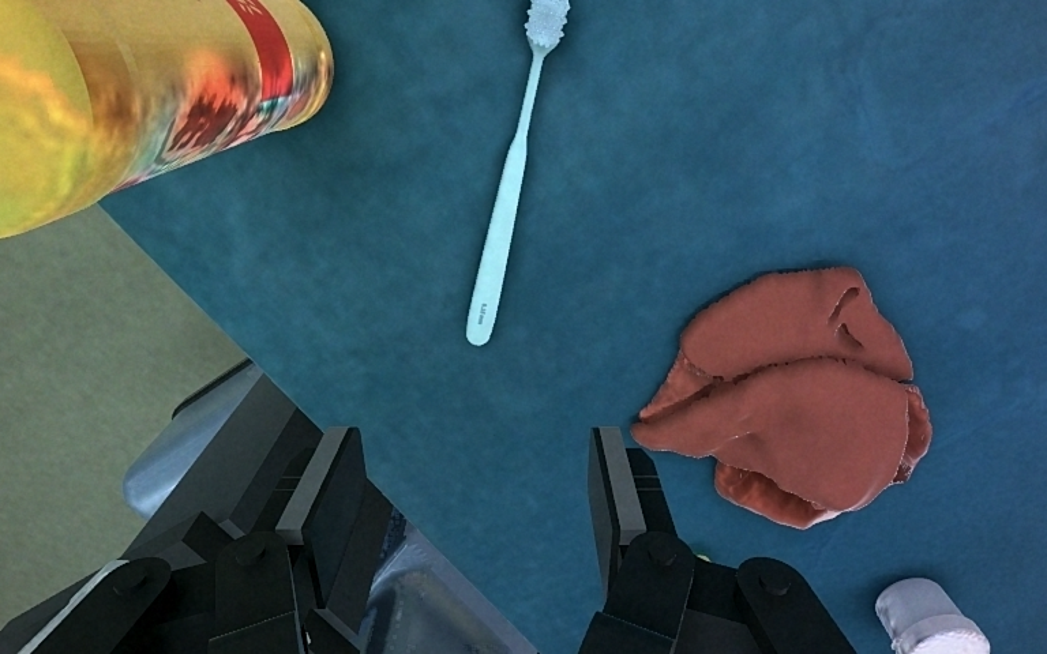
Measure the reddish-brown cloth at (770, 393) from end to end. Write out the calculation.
True size ≈ 14.4 cm
Endpoints: (715, 302), (842, 512)
Size in the image = sqrt((842 - 715)^2 + (512 - 302)^2) = 245 px
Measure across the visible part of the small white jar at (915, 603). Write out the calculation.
True size ≈ 4.8 cm
Endpoints: (878, 617), (945, 593)
Size in the image = sqrt((945 - 878)^2 + (617 - 593)^2) = 71 px
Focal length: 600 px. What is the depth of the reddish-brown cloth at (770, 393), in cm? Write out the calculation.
Distance from the camera = focal length * true size / size in the image = 600 * 14.4 / 245 = 35.3 cm
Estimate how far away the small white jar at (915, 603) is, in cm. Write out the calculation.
Distance from the camera = focal length * true size / size in the image = 600 * 4.8 / 71 = 40.6 cm
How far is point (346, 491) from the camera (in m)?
0.141
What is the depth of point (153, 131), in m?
0.147
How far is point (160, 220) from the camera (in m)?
0.322
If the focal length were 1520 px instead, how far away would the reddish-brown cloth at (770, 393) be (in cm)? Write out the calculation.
Distance from the camera = focal length * true size / size in the image = 1520 * 14.4 / 245 = 89.3 cm
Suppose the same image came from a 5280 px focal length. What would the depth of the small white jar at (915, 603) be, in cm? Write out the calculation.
Distance from the camera = focal length * true size / size in the image = 5280 * 4.8 / 71 = 357.0 cm
